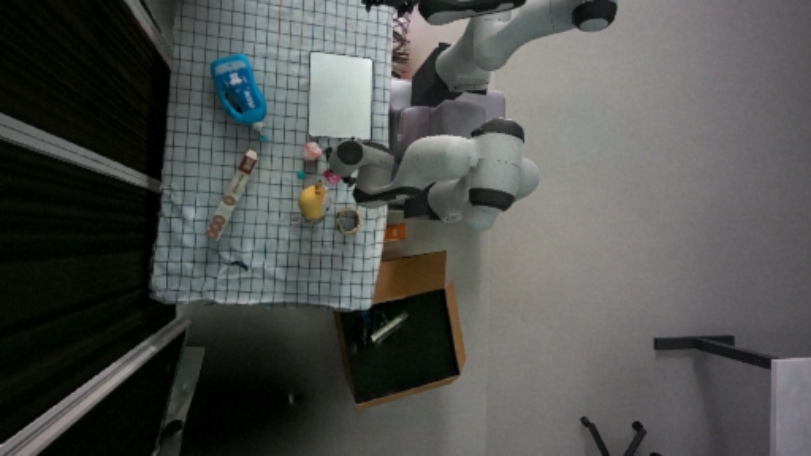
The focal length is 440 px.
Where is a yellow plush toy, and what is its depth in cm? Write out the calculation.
Pixel: (309, 200)
Edge pixels: (298, 200), (327, 211)
Size in pixels = √((327 − 298)² + (211 − 200)²) = 31 px
Real size ≈ 9.9 cm
Distance from the camera = focal length × real size ÷ size in pixels = 440 × 9.9 ÷ 31 = 140.5 cm
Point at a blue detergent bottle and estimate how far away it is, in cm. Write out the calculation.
Pixel: (239, 70)
Edge pixels: (224, 57), (252, 123)
Size in pixels = √((252 − 224)² + (123 − 57)²) = 72 px
Real size ≈ 22.3 cm
Distance from the camera = focal length × real size ÷ size in pixels = 440 × 22.3 ÷ 72 = 136.3 cm
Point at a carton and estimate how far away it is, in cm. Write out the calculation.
Pixel: (431, 311)
Edge pixels: (386, 259), (411, 395)
Size in pixels = √((411 − 386)² + (395 − 259)²) = 138 px
Real size ≈ 62.7 cm
Distance from the camera = focal length × real size ÷ size in pixels = 440 × 62.7 ÷ 138 = 199.9 cm
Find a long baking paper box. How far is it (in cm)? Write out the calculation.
Pixel: (227, 200)
Edge pixels: (210, 238), (254, 152)
Size in pixels = √((254 − 210)² + (238 − 152)²) = 97 px
Real size ≈ 31.4 cm
Distance from the camera = focal length × real size ÷ size in pixels = 440 × 31.4 ÷ 97 = 142.4 cm
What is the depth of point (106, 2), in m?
1.16
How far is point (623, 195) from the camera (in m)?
2.65
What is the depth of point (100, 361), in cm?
115.2
